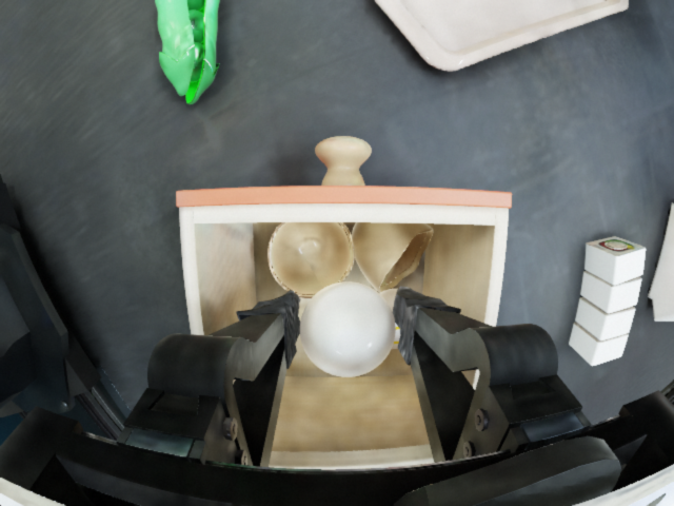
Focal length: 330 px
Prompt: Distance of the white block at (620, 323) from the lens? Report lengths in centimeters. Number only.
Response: 17.8

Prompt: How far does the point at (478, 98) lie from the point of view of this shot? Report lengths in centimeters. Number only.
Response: 17.5

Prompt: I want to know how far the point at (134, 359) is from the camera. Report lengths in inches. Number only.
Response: 8.9

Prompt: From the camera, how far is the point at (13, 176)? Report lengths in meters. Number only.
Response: 0.183

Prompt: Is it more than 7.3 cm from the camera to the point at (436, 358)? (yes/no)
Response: Yes

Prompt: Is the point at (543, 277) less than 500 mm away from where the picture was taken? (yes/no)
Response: Yes

